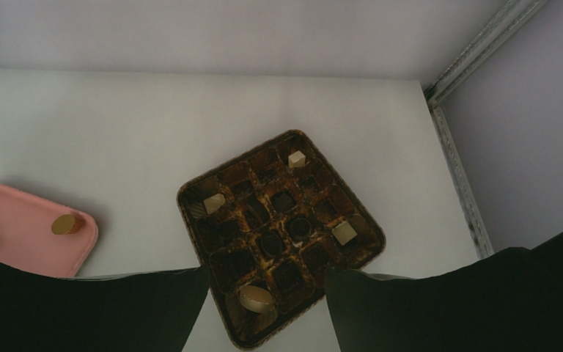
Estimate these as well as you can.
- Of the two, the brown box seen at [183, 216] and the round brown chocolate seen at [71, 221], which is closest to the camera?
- the brown box
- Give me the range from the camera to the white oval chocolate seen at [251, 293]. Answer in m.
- 0.205 metres or so.
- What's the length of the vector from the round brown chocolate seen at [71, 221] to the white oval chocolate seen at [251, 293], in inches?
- Best guess: 10.2 inches.
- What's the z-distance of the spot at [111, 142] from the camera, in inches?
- Around 12.2 inches.
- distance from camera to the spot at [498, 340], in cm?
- 2.3 centimetres.
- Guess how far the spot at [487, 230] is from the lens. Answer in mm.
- It's 295 millimetres away.
